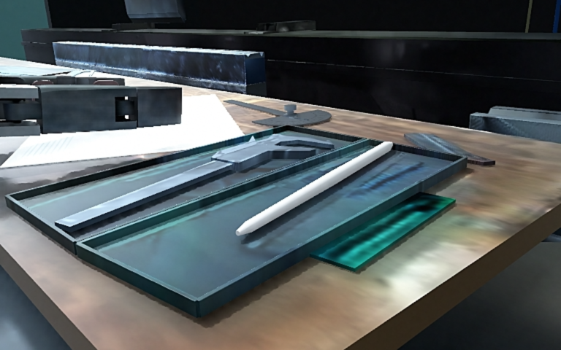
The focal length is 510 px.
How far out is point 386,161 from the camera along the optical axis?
39.7cm

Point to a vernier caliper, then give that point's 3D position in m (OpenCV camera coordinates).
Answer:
(261, 151), at (-0.016, -0.019, 0.412)

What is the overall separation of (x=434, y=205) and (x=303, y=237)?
9.1 cm

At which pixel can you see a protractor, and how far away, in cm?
[318, 117], 56.8 cm

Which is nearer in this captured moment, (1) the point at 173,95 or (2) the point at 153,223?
(2) the point at 153,223

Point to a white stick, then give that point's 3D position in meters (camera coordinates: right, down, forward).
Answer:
(282, 205), at (0.001, 0.018, 0.298)

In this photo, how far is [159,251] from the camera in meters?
0.265

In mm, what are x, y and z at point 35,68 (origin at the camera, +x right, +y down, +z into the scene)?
(-576, -250, 1200)

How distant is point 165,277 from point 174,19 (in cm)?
79.5

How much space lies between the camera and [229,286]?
0.720ft

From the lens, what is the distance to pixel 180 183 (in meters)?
0.349

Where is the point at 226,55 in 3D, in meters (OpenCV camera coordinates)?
(-0.087, -0.191, 0.812)

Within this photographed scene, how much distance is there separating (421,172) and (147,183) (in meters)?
0.198

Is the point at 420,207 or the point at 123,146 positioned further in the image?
the point at 123,146

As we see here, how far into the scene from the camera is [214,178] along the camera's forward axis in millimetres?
375

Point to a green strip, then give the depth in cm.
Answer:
[402,214], 30.0 cm

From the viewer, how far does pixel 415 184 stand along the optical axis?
12.94 inches

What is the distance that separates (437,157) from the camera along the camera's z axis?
399 mm

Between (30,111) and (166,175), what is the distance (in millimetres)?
111

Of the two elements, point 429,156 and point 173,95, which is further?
point 173,95

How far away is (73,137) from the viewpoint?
526mm
